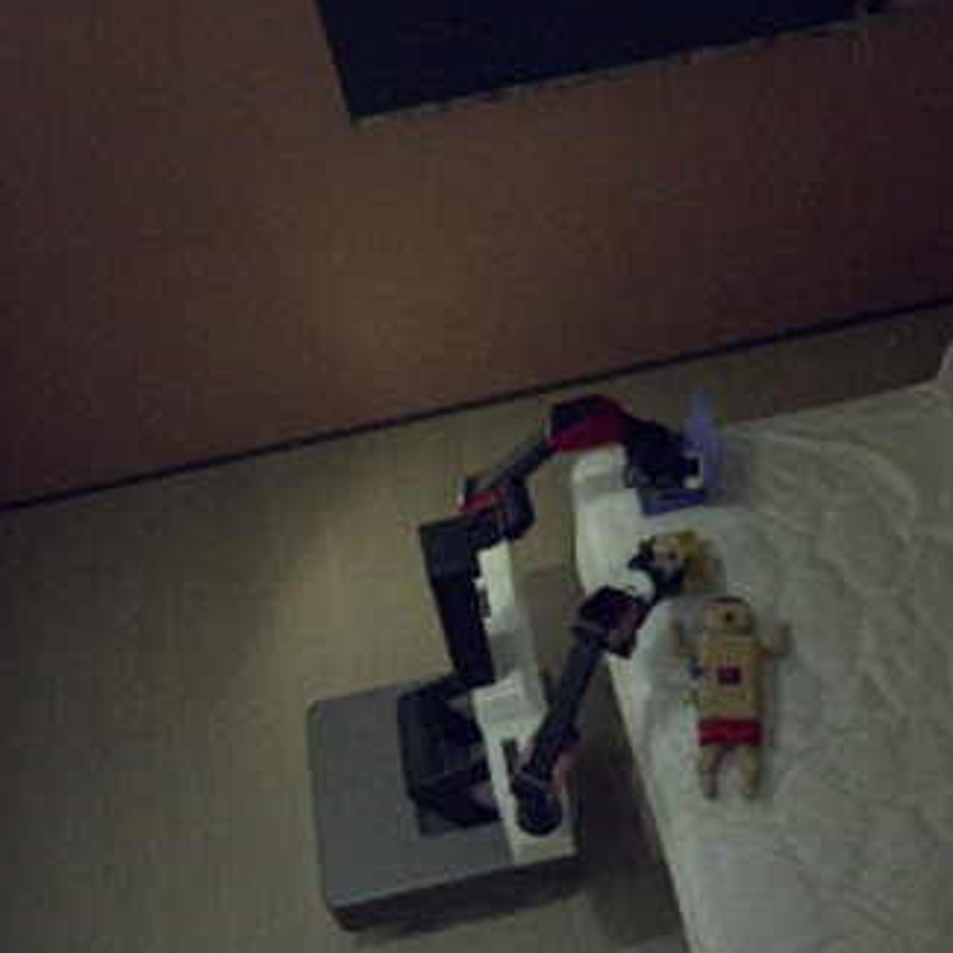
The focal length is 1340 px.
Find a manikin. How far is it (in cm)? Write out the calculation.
Pixel: (725, 722)
Endpoints: (724, 597), (758, 783)
Size in the image = √((758 − 724)² + (783 − 597)²) = 189 px
Actual size ≈ 39.4 cm
Depth = focal length × actual size ÷ size in the image = 1340 × 39.4 ÷ 189 = 279.3 cm
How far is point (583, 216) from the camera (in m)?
3.508
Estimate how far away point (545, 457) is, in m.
2.644
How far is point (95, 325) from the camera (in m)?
3.397
